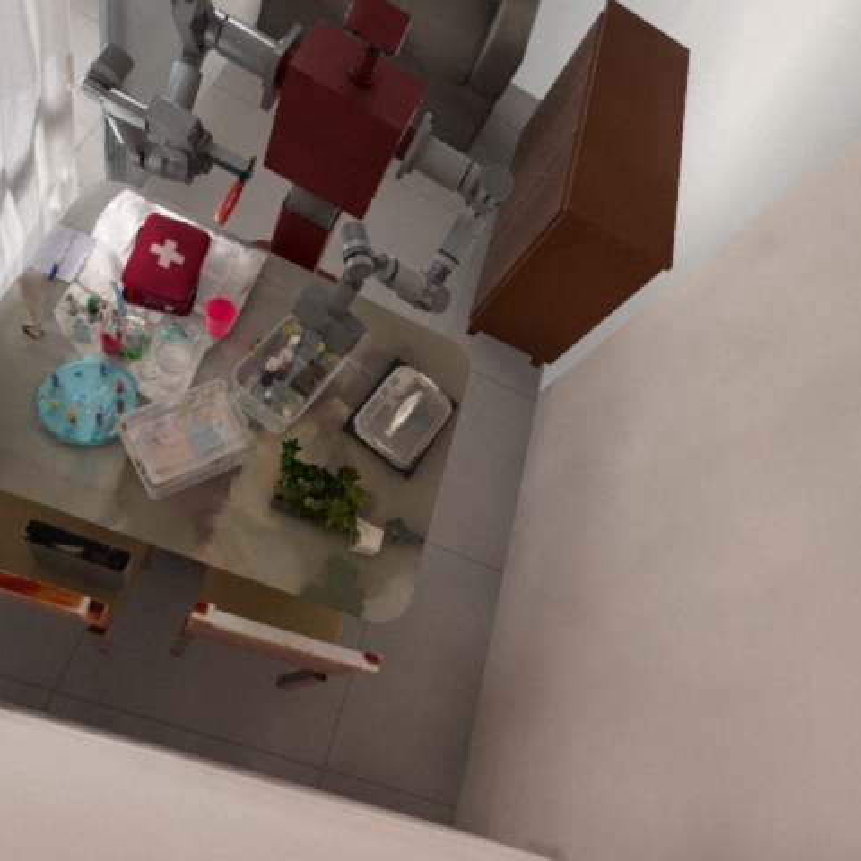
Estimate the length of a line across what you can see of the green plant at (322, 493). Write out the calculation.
Physical size ≈ 18.9 cm
Endpoints: (280, 471), (355, 511)
Size in pixels = √((355 - 280)² + (511 - 471)²) = 85 px
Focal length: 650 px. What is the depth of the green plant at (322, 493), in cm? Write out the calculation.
Depth = focal length · physical size / size in pixels = 650 · 18.9 / 85 = 144.5 cm
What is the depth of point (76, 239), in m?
1.509
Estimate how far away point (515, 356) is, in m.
2.926
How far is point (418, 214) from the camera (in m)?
3.024
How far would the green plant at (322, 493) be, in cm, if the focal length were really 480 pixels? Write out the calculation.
Depth = focal length · physical size / size in pixels = 480 · 18.9 / 85 = 106.7 cm
